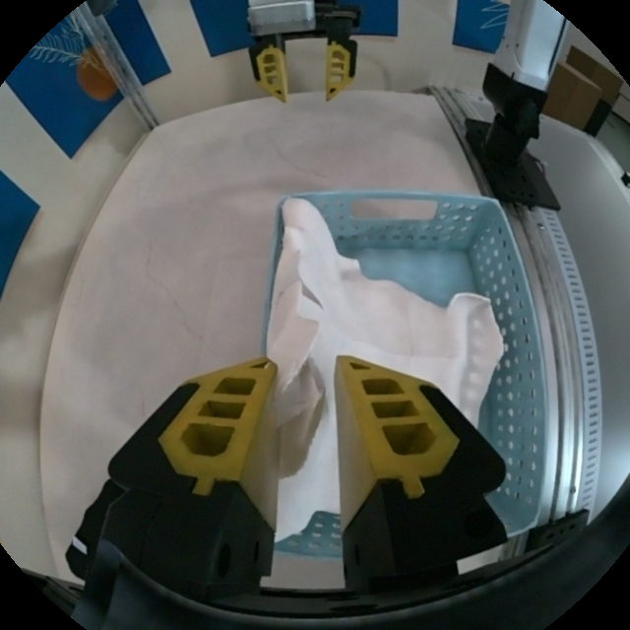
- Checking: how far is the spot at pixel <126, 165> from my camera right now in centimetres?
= 46.6
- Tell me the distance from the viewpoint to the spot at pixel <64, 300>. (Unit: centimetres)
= 34.6
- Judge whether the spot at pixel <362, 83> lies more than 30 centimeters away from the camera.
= Yes.
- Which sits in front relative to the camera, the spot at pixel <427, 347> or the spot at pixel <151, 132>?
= spot at pixel <427, 347>
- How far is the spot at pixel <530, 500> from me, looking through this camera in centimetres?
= 17.3
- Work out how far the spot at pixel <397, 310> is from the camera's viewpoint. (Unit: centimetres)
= 20.6
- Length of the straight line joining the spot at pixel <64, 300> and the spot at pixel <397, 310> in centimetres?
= 55.3
